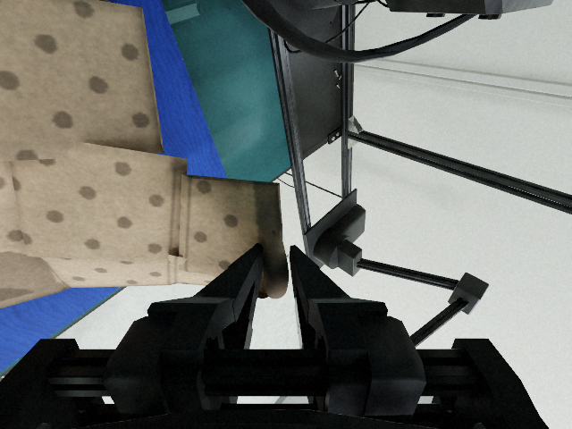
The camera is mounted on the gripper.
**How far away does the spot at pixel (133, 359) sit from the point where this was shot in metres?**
roughly 0.081 m

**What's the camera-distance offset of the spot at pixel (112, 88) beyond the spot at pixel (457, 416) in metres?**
roughly 0.058 m

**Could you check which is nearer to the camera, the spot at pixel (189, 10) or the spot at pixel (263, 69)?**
the spot at pixel (189, 10)

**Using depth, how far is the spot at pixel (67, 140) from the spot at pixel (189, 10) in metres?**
roughly 0.275 m

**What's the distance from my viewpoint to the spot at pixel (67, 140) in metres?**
roughly 0.146 m

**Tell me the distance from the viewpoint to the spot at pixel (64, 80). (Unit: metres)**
roughly 0.142 m

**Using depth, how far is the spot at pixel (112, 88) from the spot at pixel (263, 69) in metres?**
roughly 0.332 m

